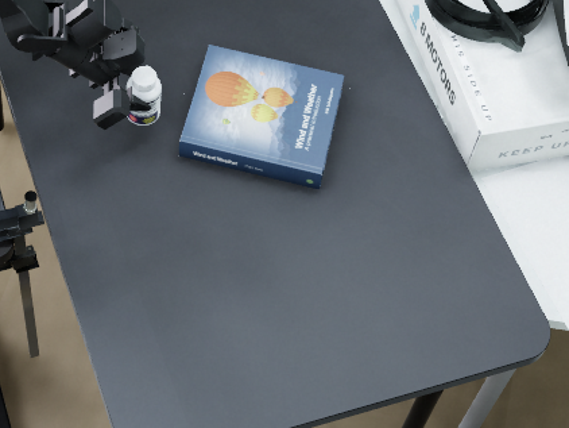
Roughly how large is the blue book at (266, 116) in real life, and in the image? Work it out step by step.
Actual size ≈ 23.6 cm
Endpoints: (193, 99), (332, 132)
Size in pixels = √((332 - 193)² + (132 - 99)²) = 143 px
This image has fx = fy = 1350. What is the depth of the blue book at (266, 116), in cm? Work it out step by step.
Distance from the camera = focal length × actual size / size in pixels = 1350 × 23.6 / 143 = 222.8 cm
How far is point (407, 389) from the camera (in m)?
2.015
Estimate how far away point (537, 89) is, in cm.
222.1
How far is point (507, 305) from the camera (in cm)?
209.8
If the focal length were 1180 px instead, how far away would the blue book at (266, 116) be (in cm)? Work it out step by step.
Distance from the camera = focal length × actual size / size in pixels = 1180 × 23.6 / 143 = 194.7 cm
